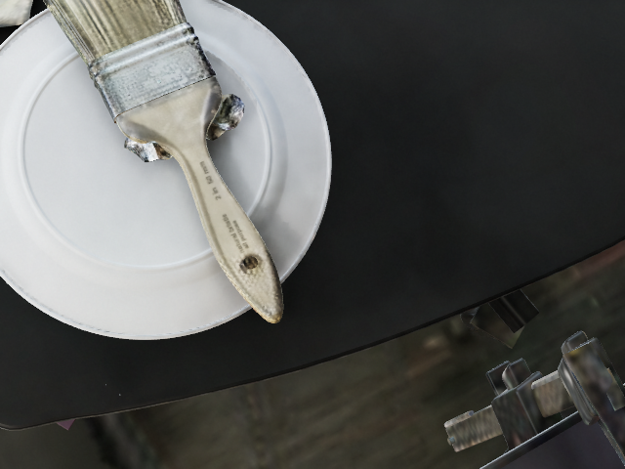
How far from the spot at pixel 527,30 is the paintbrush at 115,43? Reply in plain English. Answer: Looks like 10.5 in.
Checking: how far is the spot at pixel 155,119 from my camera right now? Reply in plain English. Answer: About 27.1 in.
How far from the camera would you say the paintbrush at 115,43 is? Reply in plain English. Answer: Somewhere near 27.4 in.
